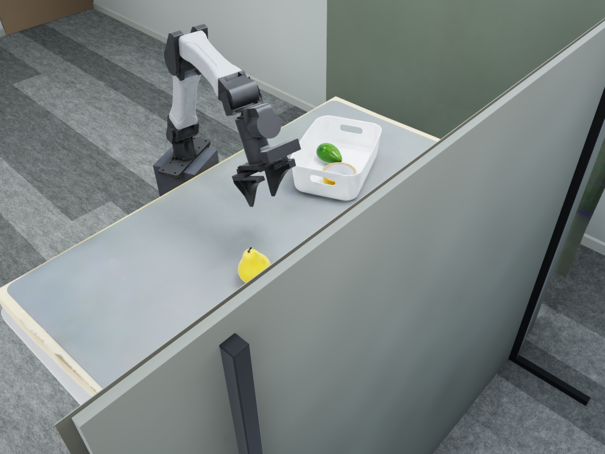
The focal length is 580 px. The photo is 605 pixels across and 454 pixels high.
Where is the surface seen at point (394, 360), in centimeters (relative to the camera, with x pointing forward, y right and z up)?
(113.6, 18.0, -26.0)

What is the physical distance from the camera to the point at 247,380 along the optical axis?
2.229 ft

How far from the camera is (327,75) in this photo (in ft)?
7.961

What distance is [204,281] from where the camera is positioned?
1354mm

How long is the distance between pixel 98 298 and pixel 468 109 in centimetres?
138.4

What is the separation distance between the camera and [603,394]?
1.997 metres

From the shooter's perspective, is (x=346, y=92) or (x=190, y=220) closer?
(x=190, y=220)

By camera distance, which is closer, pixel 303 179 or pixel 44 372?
pixel 303 179

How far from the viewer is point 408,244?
926 mm

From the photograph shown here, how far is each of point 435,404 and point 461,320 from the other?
317 mm

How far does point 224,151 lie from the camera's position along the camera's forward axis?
10.406ft

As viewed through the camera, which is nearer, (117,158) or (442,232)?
(442,232)

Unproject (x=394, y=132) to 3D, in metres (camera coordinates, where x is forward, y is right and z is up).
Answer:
(1.825, 0.290, 0.297)

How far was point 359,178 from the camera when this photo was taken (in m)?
1.525

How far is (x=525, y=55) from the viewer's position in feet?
5.868

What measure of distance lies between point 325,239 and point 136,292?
0.748 metres

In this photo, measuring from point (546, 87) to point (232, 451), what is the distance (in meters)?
0.841
